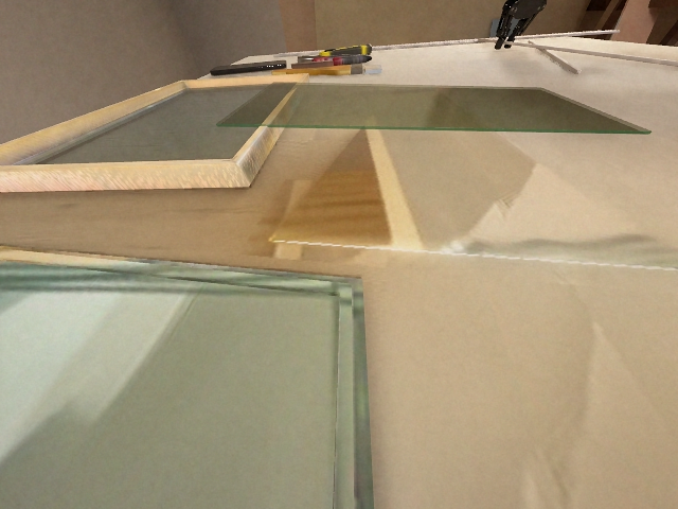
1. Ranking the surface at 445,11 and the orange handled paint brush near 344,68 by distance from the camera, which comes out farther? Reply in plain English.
The surface at 445,11 is further away.
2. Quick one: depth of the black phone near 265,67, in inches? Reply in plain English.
Somewhere near 18.1 inches.
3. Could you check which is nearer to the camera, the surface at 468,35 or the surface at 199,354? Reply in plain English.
Closer: the surface at 199,354
